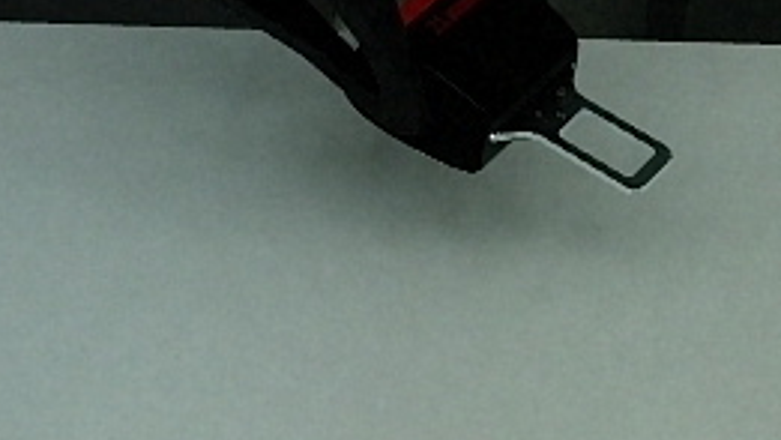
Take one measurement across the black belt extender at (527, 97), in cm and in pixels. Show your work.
Physical size: about 4.5 cm
Edges: (484, 167), (571, 27)
Size in pixels = sqrt((571 - 484)^2 + (167 - 27)^2) = 165 px
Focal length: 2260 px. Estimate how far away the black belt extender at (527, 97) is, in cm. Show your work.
Depth = focal length * physical size / size in pixels = 2260 * 4.5 / 165 = 61.6 cm
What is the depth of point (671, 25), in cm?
114.1
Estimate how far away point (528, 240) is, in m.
0.664
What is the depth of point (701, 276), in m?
0.655
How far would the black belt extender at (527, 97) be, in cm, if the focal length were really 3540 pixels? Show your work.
Depth = focal length * physical size / size in pixels = 3540 * 4.5 / 165 = 96.5 cm
